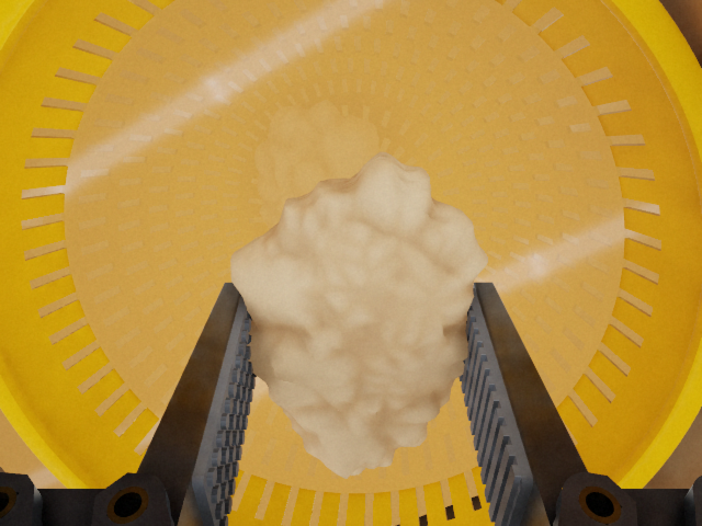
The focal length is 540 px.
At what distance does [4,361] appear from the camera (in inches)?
6.97

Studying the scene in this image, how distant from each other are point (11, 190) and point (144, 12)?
0.070 m

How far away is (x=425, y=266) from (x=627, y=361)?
99 mm

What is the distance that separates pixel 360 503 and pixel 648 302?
132mm

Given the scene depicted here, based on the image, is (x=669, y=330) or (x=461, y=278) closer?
(x=461, y=278)

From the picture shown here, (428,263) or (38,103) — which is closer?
(428,263)

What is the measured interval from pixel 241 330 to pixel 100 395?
114mm

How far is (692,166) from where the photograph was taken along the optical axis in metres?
0.137

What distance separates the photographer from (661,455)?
0.516ft

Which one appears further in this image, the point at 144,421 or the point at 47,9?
the point at 144,421

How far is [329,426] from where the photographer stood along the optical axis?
0.449 ft

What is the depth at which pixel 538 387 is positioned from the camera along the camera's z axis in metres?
0.106

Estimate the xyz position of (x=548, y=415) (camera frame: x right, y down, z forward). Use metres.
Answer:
(0.037, 0.029, 0.101)

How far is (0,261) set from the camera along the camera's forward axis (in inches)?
6.92

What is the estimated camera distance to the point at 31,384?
0.606 ft

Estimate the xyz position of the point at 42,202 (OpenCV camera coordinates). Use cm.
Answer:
(-10.6, -2.1, 18.5)

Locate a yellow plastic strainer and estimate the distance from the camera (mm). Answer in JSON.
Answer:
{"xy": [621, 435], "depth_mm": 169}

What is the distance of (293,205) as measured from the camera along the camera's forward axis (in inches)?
4.67
